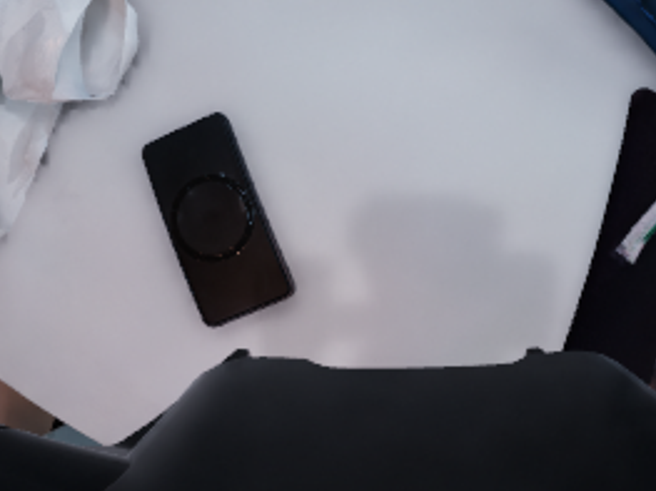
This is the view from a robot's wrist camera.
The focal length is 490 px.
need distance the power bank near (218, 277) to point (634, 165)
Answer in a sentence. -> My estimate is 33 cm.
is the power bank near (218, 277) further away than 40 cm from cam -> no
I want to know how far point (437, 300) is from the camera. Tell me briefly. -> About 35 cm from the camera.
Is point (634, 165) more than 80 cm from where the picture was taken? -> no
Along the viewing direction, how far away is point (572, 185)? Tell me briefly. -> Estimated at 34 cm.
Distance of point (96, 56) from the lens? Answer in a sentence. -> I'd estimate 36 cm.
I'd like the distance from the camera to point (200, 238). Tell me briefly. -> Somewhere near 34 cm.
